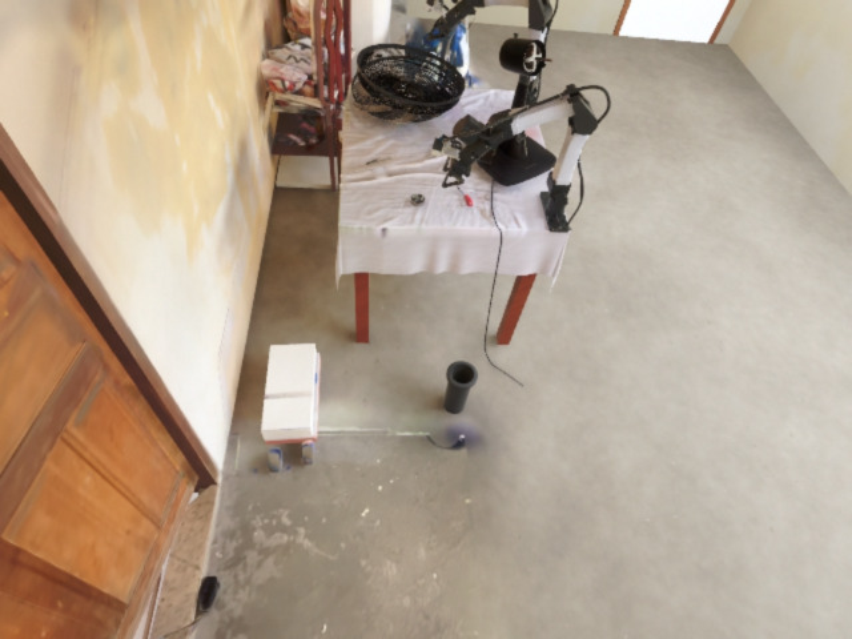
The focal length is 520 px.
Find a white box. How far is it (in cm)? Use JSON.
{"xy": [297, 412], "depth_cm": 199.7}
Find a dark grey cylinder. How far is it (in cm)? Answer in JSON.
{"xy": [466, 376], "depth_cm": 213.3}
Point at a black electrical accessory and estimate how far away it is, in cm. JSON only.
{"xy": [208, 587], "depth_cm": 172.6}
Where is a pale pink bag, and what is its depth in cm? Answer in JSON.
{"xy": [268, 69], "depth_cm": 256.2}
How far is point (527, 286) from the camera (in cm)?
213.4
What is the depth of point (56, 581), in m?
1.180
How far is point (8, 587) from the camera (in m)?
1.038
